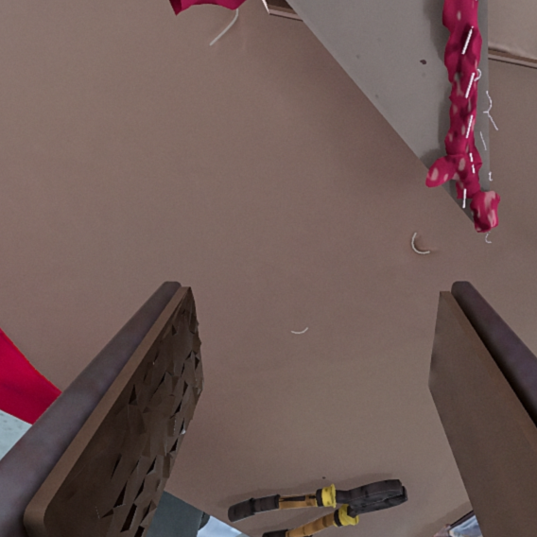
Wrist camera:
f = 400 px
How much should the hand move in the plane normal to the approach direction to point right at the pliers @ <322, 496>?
0.4 centimeters right, 28.7 centimeters down
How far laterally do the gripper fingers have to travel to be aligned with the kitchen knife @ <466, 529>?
14.2 centimeters right
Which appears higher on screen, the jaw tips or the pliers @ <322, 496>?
the jaw tips
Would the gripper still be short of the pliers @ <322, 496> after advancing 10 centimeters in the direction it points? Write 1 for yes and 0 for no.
1
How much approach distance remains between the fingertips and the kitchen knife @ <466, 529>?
18.0 centimeters
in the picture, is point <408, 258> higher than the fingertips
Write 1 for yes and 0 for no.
1
